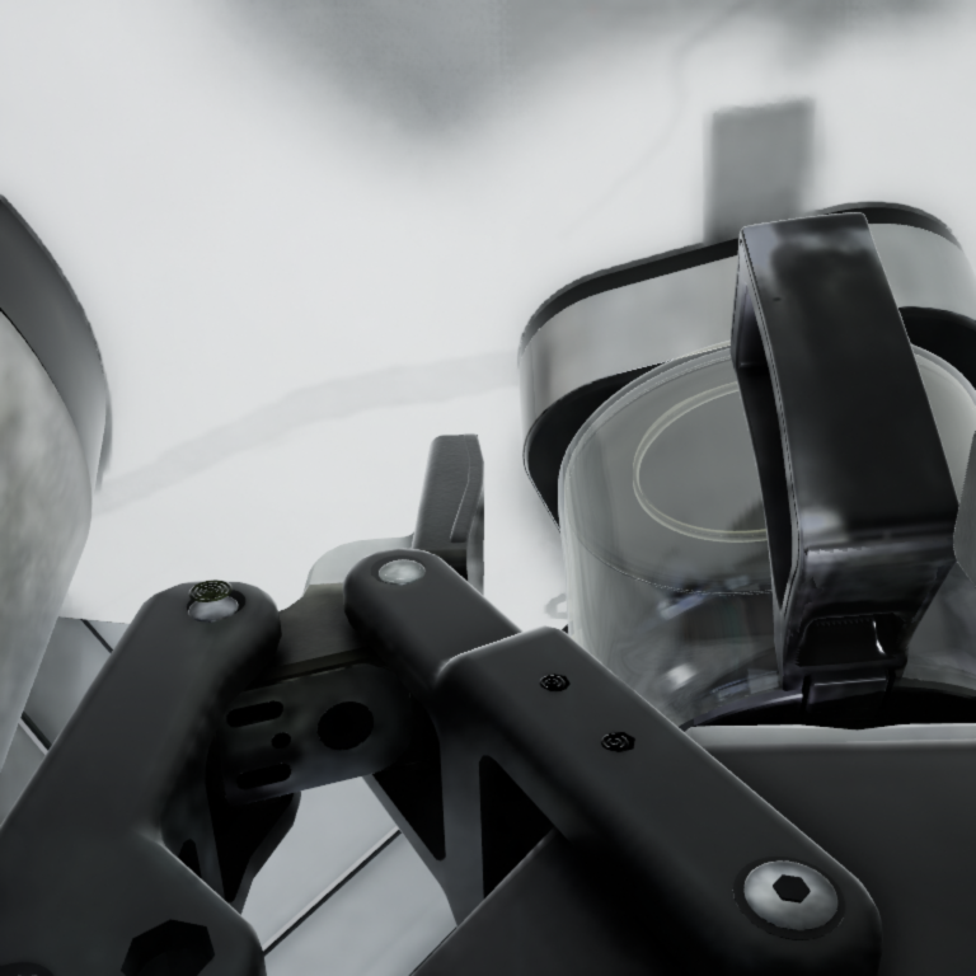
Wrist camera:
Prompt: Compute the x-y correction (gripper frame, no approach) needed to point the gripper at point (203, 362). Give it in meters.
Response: The alignment correction needed for point (203, 362) in the end effector's frame is 0.130 m left and 0.056 m down.

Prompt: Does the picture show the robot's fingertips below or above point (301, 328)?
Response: In the picture, the robot's fingertips are below point (301, 328).

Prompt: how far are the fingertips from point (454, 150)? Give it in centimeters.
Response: I estimate 17.0 cm.

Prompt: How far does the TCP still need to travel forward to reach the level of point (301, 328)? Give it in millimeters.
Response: It's 193 mm.

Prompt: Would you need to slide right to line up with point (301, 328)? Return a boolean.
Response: false

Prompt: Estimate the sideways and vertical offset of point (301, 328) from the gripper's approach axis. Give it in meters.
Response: The gripper should go 0.096 m left and 0.042 m down.

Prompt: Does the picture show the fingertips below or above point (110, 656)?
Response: In the picture, the fingertips are above point (110, 656).

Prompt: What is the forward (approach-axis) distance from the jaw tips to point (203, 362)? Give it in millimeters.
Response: Looks like 199 mm.

